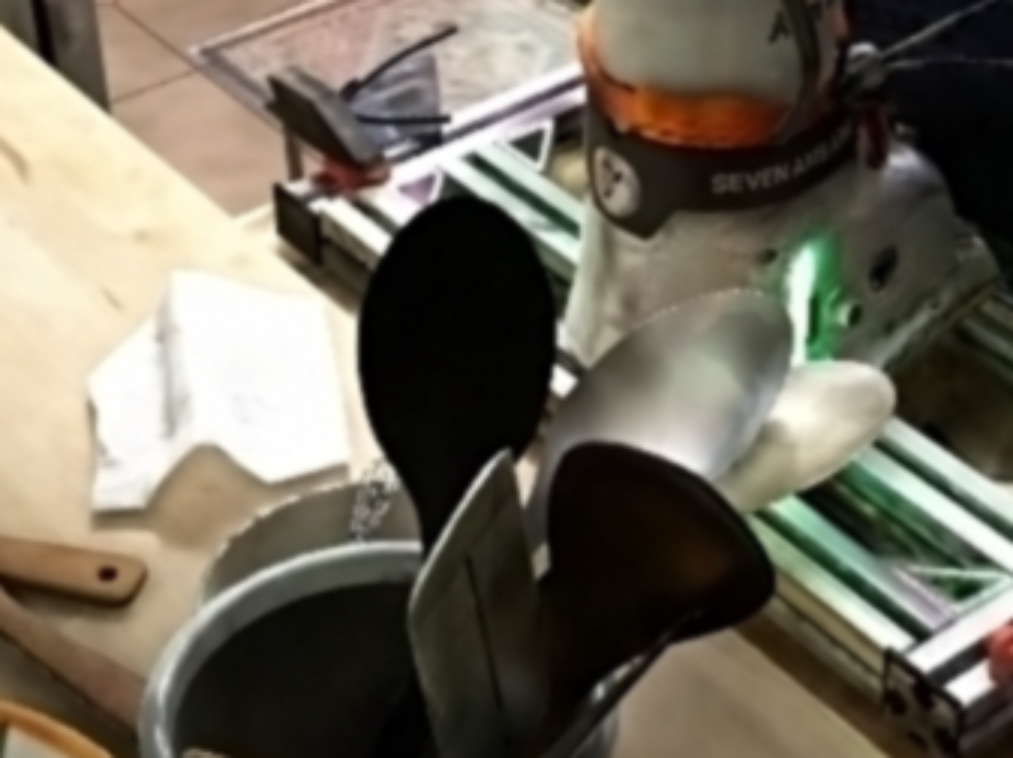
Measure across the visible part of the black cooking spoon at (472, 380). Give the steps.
Physical size ≈ 6.2 cm
Opposite edges: (358, 380), (552, 380)
Apparent size = 552 − 358 = 194 px
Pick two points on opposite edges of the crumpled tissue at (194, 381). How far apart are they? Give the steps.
Physical size ≈ 11.6 cm
Opposite edges: (93, 402), (333, 354)
Apparent size = √((333 − 93)² + (402 − 354)²) = 245 px
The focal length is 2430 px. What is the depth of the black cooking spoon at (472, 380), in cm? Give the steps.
Depth = focal length × physical size / apparent size = 2430 × 6.2 / 194 = 77.7 cm
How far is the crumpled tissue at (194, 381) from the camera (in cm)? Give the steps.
Depth = focal length × physical size / apparent size = 2430 × 11.6 / 245 = 115.1 cm
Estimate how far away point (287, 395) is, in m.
1.127
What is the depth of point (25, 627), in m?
0.992
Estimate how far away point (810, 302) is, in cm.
113.0
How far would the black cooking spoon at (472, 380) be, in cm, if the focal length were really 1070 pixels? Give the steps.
Depth = focal length × physical size / apparent size = 1070 × 6.2 / 194 = 34.2 cm
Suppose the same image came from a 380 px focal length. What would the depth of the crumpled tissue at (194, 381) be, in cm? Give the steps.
Depth = focal length × physical size / apparent size = 380 × 11.6 / 245 = 18.0 cm
